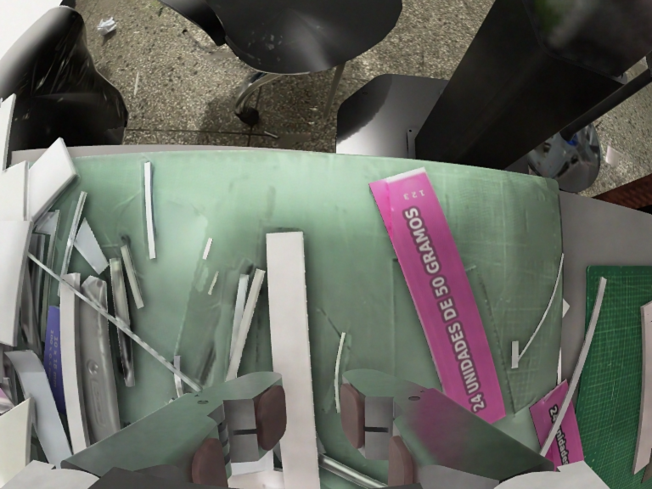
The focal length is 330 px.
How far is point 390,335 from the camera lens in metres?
0.227

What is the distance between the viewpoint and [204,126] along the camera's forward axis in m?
1.055

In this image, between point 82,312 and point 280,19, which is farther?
point 280,19

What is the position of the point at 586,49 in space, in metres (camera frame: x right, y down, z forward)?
(0.261, -0.196, 0.222)

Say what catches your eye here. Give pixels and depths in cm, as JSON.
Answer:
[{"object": "long white strip", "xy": [289, 342], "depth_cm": 21.6}, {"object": "pink label strip", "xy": [462, 347], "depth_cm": 22.3}, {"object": "green cutting mat", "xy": [598, 424], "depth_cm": 21.5}]

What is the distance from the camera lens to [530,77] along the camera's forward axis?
28.5 cm

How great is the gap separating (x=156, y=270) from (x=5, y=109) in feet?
0.980

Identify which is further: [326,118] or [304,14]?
[326,118]

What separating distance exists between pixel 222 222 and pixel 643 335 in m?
0.415

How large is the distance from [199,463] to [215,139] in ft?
3.632

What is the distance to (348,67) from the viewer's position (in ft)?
3.550

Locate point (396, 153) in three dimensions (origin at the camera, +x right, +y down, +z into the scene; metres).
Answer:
(0.170, -0.219, 0.770)

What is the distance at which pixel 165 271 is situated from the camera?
9.06 inches

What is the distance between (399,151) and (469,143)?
30.6cm

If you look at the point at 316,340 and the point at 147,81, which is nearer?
the point at 316,340

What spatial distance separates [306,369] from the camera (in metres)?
0.212

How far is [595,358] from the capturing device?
0.224 meters

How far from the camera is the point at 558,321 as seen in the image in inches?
9.00
